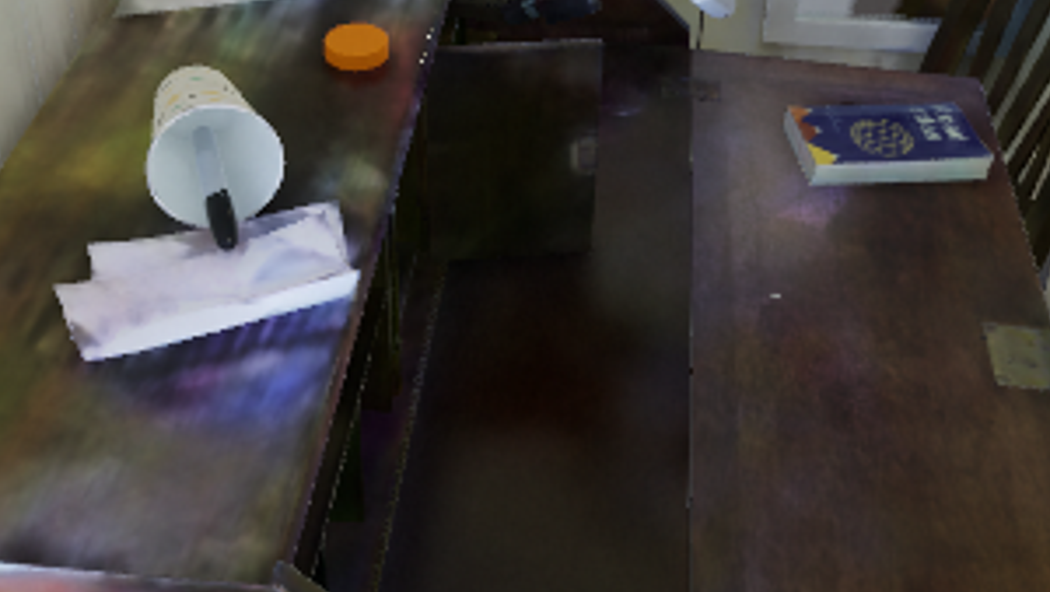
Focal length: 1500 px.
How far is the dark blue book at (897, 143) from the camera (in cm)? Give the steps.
Physical span ≈ 19.9 cm
Edge pixels: (791, 146), (983, 141)
Apparent span = √((983 − 791)² + (146 − 141)²) = 192 px
Depth = focal length × physical span / apparent span = 1500 × 19.9 / 192 = 155.5 cm
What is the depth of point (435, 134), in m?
1.294
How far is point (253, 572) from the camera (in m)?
0.771
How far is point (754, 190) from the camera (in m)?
1.491
